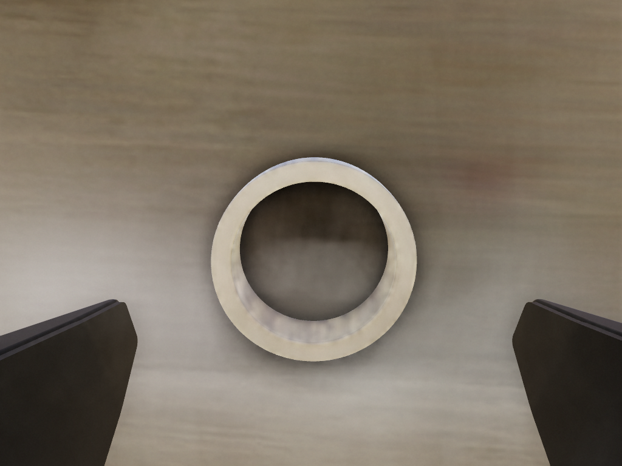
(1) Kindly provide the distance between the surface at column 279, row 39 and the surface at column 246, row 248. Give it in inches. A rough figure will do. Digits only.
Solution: 2
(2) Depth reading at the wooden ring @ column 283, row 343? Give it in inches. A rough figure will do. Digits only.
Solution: 5
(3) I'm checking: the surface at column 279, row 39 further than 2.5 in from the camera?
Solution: yes
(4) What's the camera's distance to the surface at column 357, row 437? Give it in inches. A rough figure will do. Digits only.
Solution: 6
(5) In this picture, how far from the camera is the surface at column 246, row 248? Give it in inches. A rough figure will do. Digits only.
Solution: 5
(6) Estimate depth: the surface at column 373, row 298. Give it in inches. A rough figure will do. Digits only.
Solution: 5
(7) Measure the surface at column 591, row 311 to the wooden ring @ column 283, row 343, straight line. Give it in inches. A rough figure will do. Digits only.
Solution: 3
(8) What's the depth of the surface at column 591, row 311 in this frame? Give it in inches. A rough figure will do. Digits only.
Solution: 5
